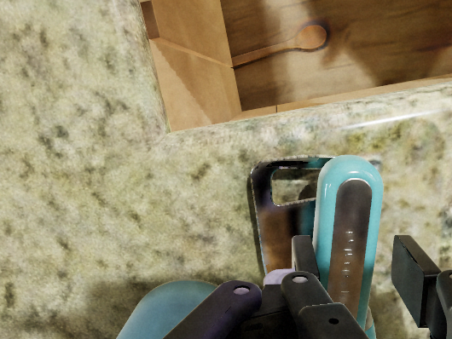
To bring the fingertips to the spot at <111, 65>, the gripper must move 108 millimetres left, 79 millimetres up and 35 millimetres forward.
Measured from the fingertips, the spot at <100, 22> is 152 millimetres away.
The TCP, moving up or down in the tool frame to center on the spot at <408, 96>, needs to go 65 millimetres up.
Measured along the approach axis, the fingertips are short of the spot at <408, 96> by 42 millimetres.
The lateral offset of the spot at <408, 96> from the gripper fingertips is 32 millimetres right.
